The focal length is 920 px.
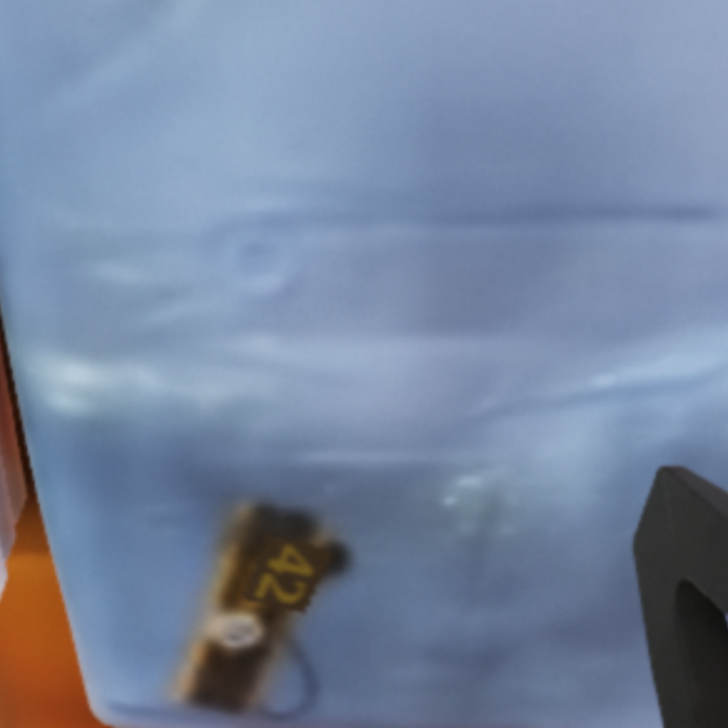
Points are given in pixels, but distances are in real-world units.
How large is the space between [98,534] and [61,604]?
3.08 inches

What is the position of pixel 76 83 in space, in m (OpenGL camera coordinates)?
(-0.039, 0.036, -0.128)

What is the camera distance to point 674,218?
0.475 ft

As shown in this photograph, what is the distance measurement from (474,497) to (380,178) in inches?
2.51

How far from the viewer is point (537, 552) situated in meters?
0.18

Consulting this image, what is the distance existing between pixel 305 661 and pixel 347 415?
0.222 ft

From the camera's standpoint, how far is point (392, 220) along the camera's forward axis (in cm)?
14.2

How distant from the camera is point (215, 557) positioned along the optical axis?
0.18 metres

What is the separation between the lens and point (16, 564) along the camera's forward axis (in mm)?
228

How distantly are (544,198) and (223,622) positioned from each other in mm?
106

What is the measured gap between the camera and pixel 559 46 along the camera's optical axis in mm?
131

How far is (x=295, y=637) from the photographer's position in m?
0.19

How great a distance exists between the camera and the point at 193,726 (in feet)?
0.69

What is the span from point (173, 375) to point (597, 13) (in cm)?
8.1

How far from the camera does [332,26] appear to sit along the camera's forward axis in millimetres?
127

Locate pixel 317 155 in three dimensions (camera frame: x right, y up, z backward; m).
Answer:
(-0.007, 0.028, -0.136)

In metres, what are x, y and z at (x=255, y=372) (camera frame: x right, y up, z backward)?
(-0.018, -0.002, -0.155)
